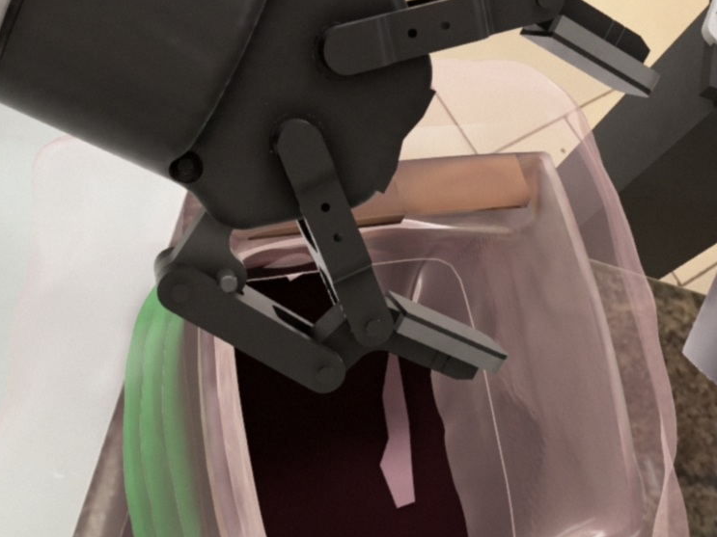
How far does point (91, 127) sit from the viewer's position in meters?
0.224

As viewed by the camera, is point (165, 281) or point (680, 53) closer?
point (165, 281)

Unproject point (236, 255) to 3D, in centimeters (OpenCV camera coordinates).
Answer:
(-3.4, -0.4, 26.2)

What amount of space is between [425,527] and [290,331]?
37.2 centimetres

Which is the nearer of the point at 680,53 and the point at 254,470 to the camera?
the point at 254,470

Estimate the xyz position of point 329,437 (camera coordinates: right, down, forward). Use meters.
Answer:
(-0.019, 0.108, 0.601)

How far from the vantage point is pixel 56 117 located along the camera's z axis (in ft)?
0.733

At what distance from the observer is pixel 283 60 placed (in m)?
0.240

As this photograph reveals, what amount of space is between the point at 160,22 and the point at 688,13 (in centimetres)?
206.9

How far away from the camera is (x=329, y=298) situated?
634 millimetres

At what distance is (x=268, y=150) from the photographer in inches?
9.67

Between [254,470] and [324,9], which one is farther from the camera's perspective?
[254,470]

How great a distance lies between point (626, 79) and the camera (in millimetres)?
264

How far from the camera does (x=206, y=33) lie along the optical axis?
0.208 m

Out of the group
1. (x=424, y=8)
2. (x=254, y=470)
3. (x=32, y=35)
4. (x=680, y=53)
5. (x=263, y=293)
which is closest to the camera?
(x=32, y=35)

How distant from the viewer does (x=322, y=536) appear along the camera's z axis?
58.2 cm

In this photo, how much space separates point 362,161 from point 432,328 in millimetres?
54

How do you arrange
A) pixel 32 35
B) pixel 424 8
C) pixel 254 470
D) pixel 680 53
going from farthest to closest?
pixel 680 53 > pixel 254 470 > pixel 424 8 > pixel 32 35

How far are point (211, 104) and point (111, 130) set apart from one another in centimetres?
2.6

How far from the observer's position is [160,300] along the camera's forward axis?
0.248m

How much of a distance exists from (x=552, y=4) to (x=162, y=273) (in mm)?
126

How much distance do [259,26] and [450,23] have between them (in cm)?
4.9

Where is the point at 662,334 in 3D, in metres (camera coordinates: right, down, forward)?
(0.242, 0.052, 0.749)
